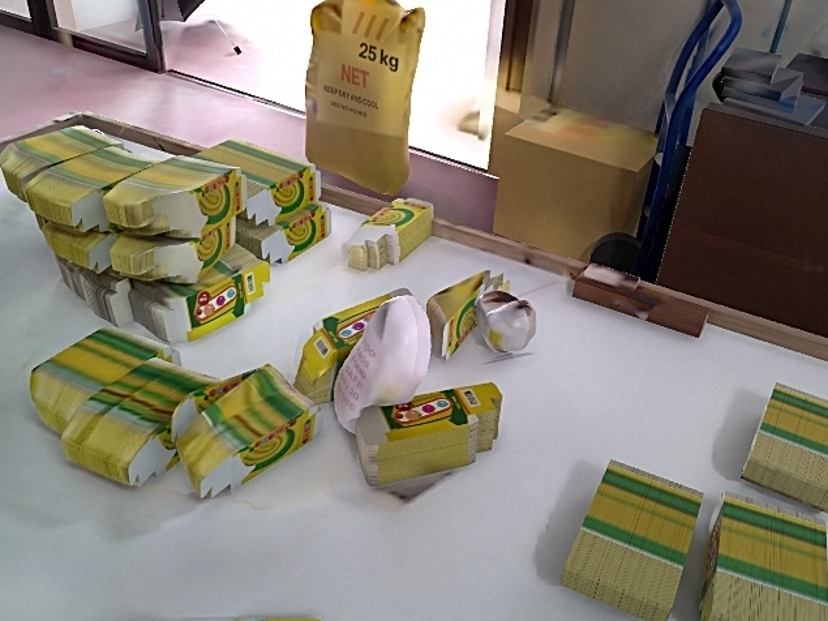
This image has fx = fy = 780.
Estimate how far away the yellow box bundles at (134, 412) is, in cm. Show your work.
True size ≈ 16.8 cm
Edges: (82, 467), (179, 366)
Size in the image = √((179 - 82)² + (467 - 366)²) = 140 px
Depth = focal length · true size / size in the image = 780 · 16.8 / 140 = 93.6 cm
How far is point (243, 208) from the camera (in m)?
1.20
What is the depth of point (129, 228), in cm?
106.9
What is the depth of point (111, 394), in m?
0.94
